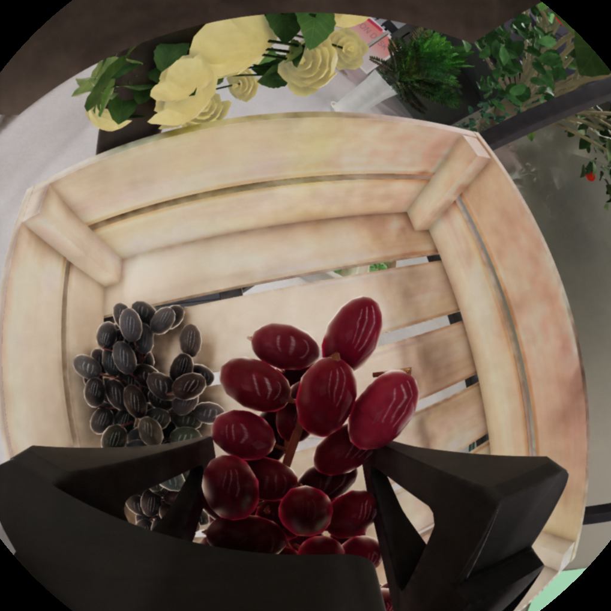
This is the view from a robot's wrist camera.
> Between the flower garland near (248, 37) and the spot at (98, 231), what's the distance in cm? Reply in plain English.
My estimate is 19.3 cm.
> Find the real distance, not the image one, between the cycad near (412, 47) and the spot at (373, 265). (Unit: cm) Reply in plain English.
~145.0 cm
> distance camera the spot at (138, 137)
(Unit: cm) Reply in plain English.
Around 12.4 cm.
